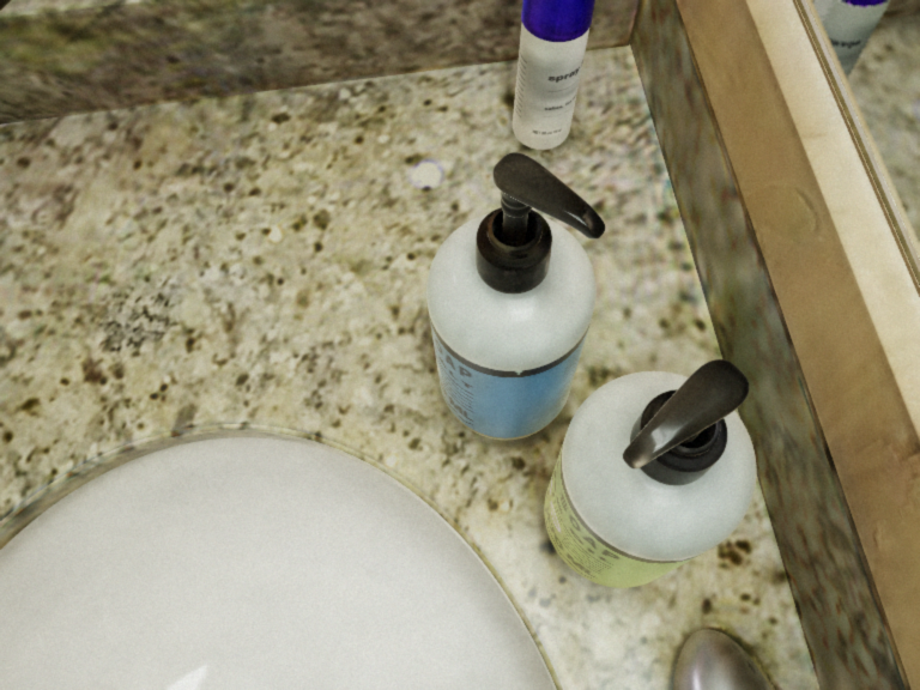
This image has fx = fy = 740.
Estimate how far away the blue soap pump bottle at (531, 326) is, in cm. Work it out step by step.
Actual size: about 6.1 cm
Edge pixels: (431, 326), (589, 326)
Apparent size = 589 - 431 = 158 px
Distance from the camera = focal length * actual size / apparent size = 740 * 6.1 / 158 = 28.6 cm
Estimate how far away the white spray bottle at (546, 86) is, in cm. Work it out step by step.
Actual size: about 3.4 cm
Edge pixels: (516, 84), (577, 90)
Apparent size = sqrt((577 - 516)^2 + (90 - 84)^2) = 61 px
Distance from the camera = focal length * actual size / apparent size = 740 * 3.4 / 61 = 41.2 cm
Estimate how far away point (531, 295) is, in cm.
27.0
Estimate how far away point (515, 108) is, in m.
0.437
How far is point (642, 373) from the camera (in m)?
0.267
